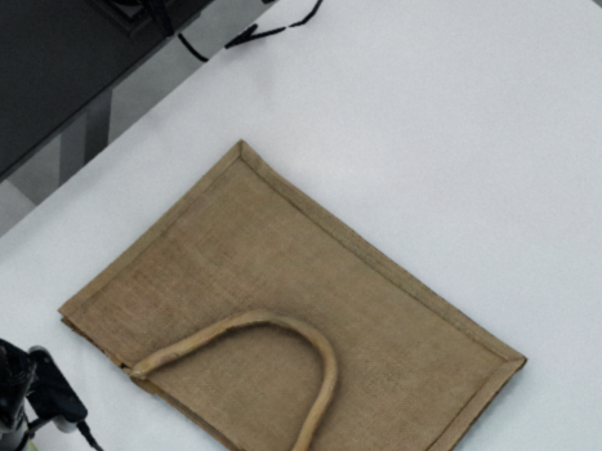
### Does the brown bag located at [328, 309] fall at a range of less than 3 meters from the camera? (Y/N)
Y

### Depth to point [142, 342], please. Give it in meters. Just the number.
2.04

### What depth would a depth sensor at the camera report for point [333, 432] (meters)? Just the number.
2.03

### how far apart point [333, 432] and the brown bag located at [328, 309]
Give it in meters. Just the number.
0.14

